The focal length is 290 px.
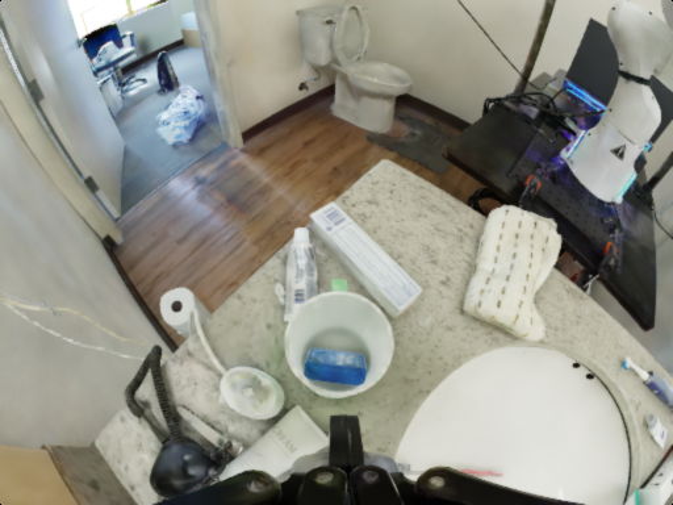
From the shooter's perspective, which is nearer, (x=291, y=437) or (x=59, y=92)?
(x=291, y=437)

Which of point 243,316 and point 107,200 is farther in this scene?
point 107,200

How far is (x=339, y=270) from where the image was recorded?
0.32 metres

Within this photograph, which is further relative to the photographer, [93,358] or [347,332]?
[93,358]

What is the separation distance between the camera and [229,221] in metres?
1.41

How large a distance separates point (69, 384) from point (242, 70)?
65.05 inches

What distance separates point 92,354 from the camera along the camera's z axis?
376 millimetres

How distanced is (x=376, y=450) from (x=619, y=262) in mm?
573

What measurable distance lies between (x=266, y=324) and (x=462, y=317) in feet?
0.69

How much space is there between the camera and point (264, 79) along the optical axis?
5.005ft

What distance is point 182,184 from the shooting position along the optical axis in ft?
5.08

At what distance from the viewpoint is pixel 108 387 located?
0.34m

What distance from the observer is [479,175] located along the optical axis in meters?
0.49

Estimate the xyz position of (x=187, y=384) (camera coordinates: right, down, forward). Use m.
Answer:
(-0.149, 0.132, 0.242)

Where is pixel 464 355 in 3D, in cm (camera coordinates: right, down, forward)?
(13.4, 10.8, 26.9)

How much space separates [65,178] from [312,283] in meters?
1.38

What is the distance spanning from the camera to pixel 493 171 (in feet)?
1.62
